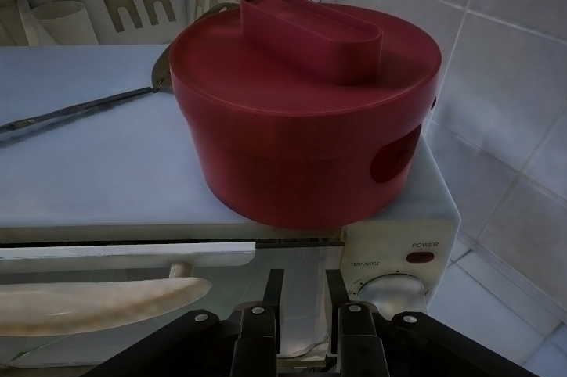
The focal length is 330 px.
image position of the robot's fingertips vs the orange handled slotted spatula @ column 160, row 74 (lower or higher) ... lower
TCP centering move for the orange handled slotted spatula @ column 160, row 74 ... left 10.5 cm; up 11.8 cm
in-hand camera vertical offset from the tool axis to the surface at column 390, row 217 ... up 3.5 cm
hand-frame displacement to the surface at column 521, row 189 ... right 21.3 cm; up 2.4 cm; forward 16.9 cm
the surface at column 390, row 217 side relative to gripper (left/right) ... right
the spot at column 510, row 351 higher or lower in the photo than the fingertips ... lower
